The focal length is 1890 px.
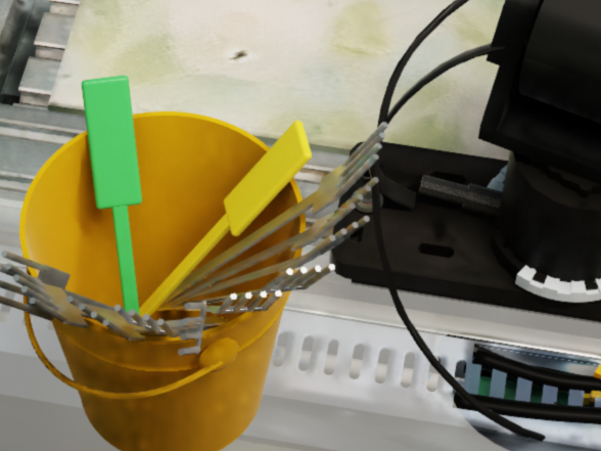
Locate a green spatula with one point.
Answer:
(122, 180)

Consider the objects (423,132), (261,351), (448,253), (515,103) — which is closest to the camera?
(261,351)

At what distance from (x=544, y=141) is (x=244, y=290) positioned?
13.7 cm

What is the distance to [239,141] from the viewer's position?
72.8cm

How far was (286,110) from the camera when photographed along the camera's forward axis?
88.8cm

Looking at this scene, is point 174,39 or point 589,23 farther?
point 174,39

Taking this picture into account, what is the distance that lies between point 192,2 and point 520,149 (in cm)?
23.2

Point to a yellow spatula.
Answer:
[294, 156]

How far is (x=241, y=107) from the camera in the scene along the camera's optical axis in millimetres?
889

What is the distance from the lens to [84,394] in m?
0.747

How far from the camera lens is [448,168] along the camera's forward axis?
840 mm

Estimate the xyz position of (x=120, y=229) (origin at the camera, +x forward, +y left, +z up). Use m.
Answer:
(0.735, 0.070, -0.002)

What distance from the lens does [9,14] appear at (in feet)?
3.211

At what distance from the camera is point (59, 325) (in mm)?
698

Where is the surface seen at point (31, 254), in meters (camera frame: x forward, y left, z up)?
(0.700, 0.100, -0.011)

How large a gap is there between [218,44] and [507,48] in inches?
8.06

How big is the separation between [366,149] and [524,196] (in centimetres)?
12.8

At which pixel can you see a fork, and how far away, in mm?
(316, 233), 667 mm

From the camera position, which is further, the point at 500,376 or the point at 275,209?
the point at 500,376

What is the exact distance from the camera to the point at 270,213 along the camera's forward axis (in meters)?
0.738
